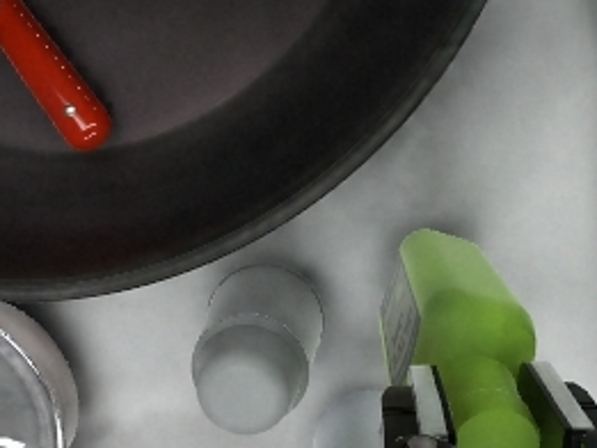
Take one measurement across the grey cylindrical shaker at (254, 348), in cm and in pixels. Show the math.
True size ≈ 3.7 cm
Opposite edges: (201, 332), (310, 365)
Size in the image = √((310 - 201)² + (365 - 332)²) = 114 px
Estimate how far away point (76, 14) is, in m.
0.238
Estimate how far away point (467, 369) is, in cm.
16.7
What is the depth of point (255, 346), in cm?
21.3
